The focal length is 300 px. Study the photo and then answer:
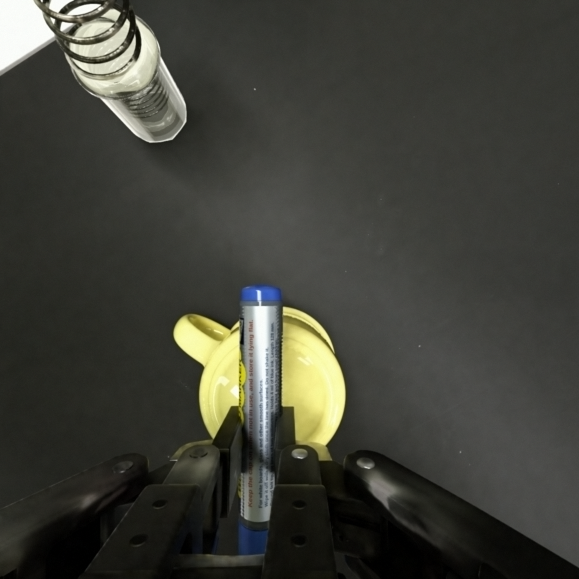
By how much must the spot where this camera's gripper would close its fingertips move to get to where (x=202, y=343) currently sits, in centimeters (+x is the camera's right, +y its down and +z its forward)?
(-4.1, -2.9, 5.2)

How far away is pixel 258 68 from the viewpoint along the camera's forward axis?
259 millimetres

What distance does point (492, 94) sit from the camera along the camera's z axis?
0.851 feet

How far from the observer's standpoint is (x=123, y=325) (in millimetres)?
257

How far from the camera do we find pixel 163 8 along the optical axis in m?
0.259

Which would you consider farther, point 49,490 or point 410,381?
point 410,381

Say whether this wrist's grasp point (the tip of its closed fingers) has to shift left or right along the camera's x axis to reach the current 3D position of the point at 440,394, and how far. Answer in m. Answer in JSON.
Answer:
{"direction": "right", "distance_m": 0.139}

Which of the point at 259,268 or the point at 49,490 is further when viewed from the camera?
the point at 259,268

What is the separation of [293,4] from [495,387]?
36.8 cm

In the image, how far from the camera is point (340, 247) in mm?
258

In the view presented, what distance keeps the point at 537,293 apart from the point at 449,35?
0.761ft

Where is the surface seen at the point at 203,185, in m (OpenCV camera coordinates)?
(-0.073, -0.088, 0.258)

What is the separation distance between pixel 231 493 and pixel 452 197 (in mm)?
266

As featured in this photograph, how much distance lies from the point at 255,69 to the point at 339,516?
307 mm

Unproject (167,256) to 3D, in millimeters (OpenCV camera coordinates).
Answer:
(-103, -28, 257)

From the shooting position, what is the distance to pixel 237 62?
0.850 feet

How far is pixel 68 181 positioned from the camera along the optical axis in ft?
0.845

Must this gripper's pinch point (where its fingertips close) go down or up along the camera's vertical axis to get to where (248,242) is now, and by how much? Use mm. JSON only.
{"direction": "up", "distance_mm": 102}

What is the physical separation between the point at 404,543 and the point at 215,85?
0.314 metres

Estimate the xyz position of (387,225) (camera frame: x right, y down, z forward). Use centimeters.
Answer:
(8.3, -5.4, 25.8)

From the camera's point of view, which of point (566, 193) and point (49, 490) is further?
point (566, 193)

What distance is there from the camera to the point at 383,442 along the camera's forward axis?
25.6 cm

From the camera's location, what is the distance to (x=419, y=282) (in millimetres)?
258

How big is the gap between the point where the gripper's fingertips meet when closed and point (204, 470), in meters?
0.056

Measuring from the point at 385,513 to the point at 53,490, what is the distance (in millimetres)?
79
